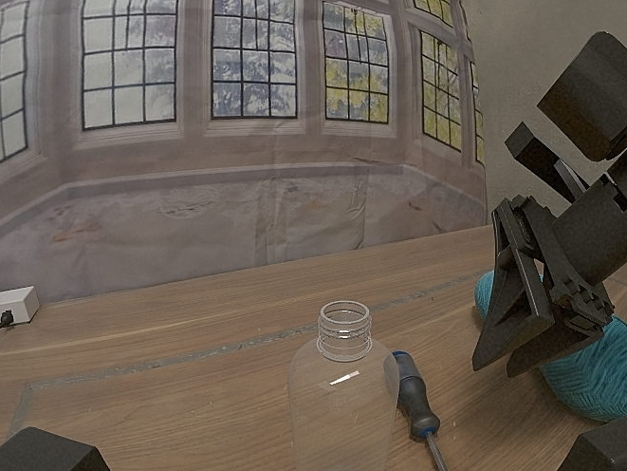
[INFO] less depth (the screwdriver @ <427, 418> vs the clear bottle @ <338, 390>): the clear bottle
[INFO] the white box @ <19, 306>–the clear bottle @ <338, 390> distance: 603 mm
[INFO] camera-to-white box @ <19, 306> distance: 441 mm
